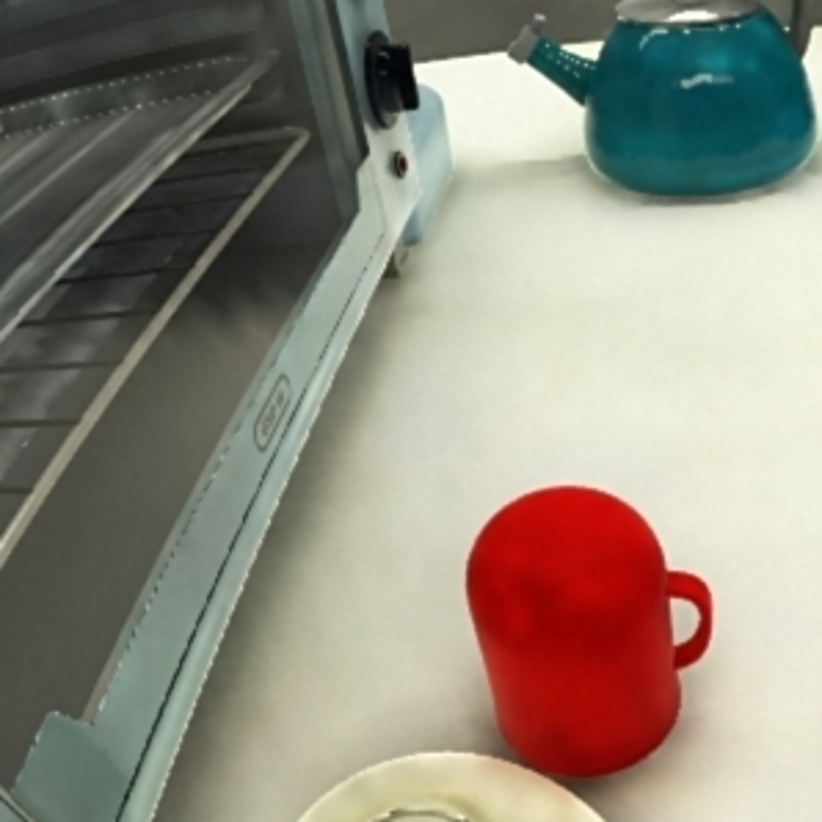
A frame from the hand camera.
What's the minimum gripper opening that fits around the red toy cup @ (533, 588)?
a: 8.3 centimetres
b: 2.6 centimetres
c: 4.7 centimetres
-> c: 4.7 centimetres
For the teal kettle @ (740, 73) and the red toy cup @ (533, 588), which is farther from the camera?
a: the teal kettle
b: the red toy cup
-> a: the teal kettle
